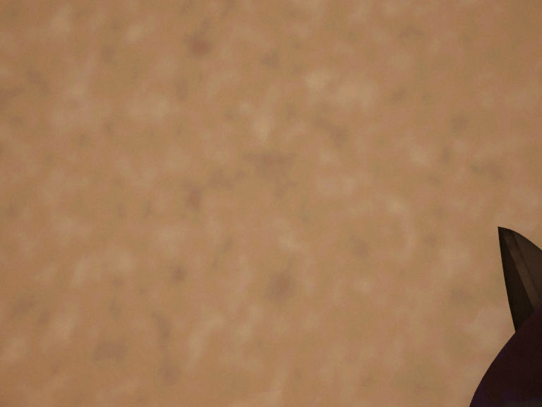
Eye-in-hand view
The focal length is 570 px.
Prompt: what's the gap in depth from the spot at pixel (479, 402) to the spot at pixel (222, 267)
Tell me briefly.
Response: by 2.3 cm

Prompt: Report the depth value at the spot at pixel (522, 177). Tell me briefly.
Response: Estimated at 8.7 cm.

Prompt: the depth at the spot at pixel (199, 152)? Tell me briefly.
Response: Approximately 9.6 cm.

